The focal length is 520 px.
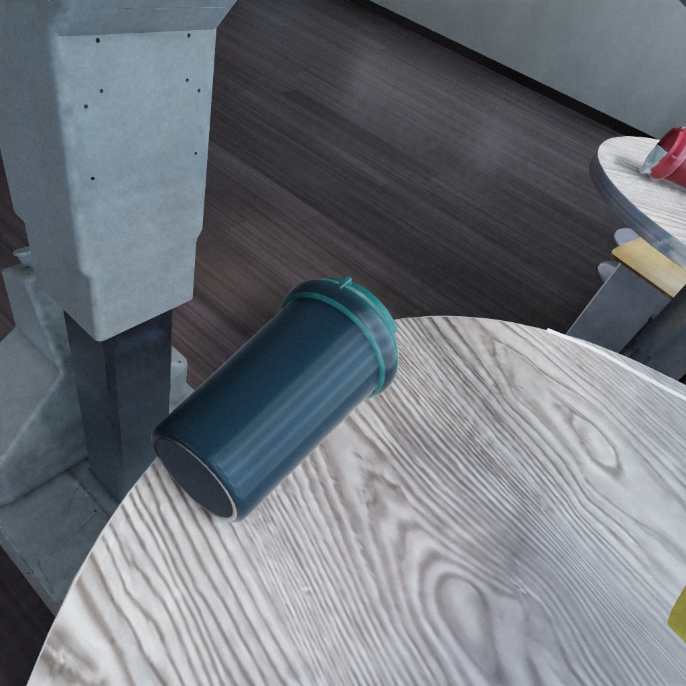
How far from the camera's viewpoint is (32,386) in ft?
3.303

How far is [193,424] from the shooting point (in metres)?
0.241

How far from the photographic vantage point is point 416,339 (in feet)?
1.373

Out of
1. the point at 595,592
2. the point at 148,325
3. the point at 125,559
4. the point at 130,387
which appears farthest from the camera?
the point at 130,387

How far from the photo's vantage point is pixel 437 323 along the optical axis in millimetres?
440

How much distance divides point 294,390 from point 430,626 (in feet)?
0.461

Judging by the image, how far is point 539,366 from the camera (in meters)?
0.434

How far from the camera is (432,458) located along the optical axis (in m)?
0.341

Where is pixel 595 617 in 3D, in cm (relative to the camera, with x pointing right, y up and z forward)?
(14.3, -15.5, 29.3)

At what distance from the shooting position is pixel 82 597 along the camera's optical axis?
23.8 centimetres

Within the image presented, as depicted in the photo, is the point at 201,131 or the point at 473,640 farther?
the point at 201,131

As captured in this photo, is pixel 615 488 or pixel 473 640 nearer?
pixel 473 640

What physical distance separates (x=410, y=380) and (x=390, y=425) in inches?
1.86

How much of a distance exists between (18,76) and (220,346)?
1319 mm

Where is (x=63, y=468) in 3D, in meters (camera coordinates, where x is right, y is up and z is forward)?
(-0.597, -0.268, 1.107)

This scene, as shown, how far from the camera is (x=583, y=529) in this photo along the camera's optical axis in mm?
332

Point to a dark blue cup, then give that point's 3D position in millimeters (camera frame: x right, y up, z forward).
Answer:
[296, 402], at (-23, -30, 261)

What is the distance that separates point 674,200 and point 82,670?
0.949 meters
